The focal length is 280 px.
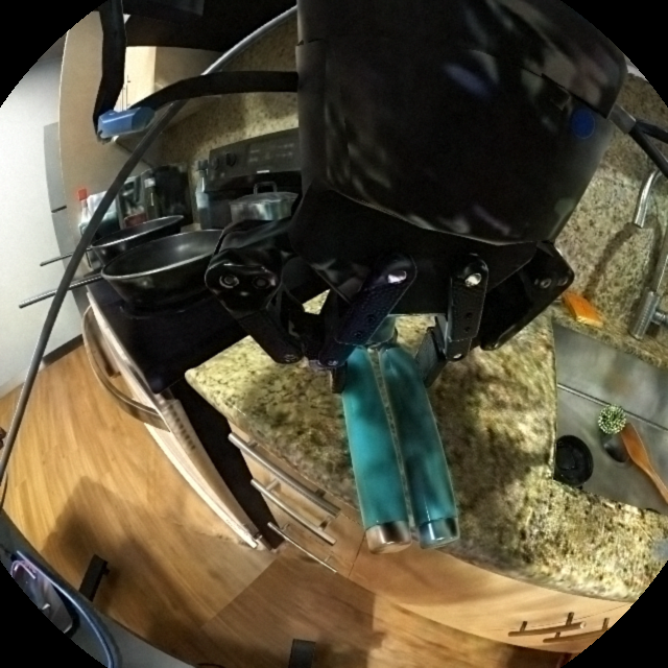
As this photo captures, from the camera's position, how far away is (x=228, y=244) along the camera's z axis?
79mm

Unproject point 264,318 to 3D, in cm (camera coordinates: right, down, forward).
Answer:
(-2.4, -0.5, 9.3)

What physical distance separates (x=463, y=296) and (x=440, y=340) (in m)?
0.052

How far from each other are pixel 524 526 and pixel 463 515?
2.14 inches

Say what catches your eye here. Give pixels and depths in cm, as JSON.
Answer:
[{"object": "green scrubber", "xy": [615, 423], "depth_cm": 33.6}, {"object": "teal can opener", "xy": [422, 467], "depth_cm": 10.8}, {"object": "wooden spatula", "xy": [628, 442], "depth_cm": 30.1}, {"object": "frying pan", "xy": [187, 256], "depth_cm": 55.0}]

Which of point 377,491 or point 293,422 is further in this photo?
point 293,422

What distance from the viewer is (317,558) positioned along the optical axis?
1.577 feet

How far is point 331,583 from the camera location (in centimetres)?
65.7

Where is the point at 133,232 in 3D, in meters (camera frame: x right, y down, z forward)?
(-0.665, -0.337, 0.710)

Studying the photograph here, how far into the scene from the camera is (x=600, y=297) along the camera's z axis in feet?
1.410

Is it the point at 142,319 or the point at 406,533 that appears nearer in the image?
the point at 406,533

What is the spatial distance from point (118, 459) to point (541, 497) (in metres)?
1.556

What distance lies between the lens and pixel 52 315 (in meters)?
0.068

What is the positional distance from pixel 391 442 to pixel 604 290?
0.681 meters

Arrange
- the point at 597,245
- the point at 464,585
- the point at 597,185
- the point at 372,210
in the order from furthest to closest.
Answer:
1. the point at 597,245
2. the point at 597,185
3. the point at 464,585
4. the point at 372,210

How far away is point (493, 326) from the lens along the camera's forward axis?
118 mm

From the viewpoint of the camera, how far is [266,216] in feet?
1.955

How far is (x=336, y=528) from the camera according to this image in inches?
14.11
